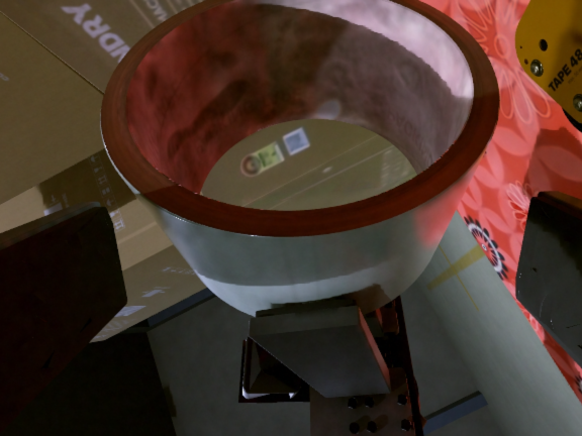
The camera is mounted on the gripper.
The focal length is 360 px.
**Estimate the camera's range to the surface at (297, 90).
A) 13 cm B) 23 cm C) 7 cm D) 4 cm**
A

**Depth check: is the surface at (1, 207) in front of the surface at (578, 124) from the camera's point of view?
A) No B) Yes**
A

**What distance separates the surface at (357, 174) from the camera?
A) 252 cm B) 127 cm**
B

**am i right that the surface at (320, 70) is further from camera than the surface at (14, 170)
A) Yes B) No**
B

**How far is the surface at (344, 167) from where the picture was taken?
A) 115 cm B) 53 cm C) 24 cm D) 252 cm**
A

